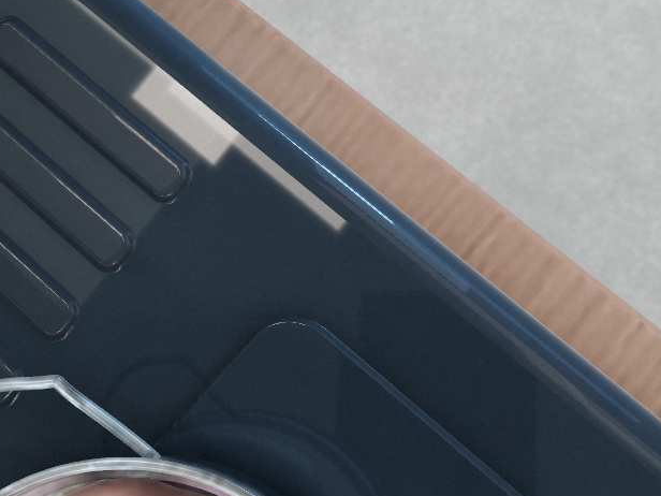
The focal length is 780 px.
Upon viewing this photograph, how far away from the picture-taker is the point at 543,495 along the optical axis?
18.0cm

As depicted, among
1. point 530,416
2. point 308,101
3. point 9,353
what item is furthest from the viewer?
point 308,101

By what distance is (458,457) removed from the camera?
181 mm

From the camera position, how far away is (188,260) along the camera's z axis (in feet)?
0.650

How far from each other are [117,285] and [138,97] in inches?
1.94

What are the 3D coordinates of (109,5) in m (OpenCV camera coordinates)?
(-0.059, -0.065, 0.208)

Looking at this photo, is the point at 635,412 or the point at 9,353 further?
the point at 9,353

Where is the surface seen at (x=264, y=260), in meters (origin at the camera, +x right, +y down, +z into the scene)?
(-0.017, 0.003, 0.195)

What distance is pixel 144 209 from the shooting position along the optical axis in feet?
0.660

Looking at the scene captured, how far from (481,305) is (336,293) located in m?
0.035

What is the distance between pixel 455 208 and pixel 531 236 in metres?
0.024

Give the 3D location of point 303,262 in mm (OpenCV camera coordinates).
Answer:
(-7, 4, 193)

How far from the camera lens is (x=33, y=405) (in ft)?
0.661

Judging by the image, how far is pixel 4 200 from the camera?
8.16 inches

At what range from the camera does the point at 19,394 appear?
202 millimetres

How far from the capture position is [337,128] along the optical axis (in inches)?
9.48

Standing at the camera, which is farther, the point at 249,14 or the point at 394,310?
the point at 249,14

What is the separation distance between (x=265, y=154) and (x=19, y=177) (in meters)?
0.066

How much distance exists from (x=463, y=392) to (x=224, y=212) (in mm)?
74

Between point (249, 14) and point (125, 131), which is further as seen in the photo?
point (249, 14)

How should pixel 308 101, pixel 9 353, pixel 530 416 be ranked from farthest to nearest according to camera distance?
1. pixel 308 101
2. pixel 9 353
3. pixel 530 416

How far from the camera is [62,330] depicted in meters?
0.201
